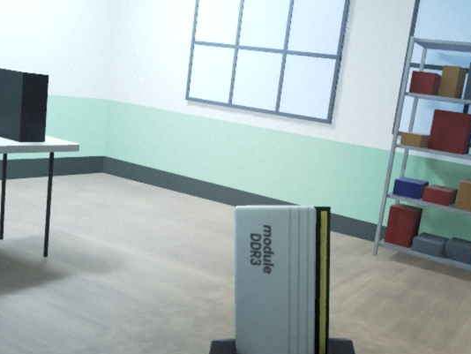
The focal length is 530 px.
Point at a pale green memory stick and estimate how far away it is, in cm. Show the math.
Location: (270, 290)
Edge pixels: (234, 293), (328, 293)
Size in pixels = 328 − 234 = 94 px
Actual size ≈ 3.1 cm
Distance from the camera = focal length × actual size / size in pixels = 530 × 3.1 / 94 = 17.5 cm
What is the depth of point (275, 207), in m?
0.168
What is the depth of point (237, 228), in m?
0.167
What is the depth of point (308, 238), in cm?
16.8
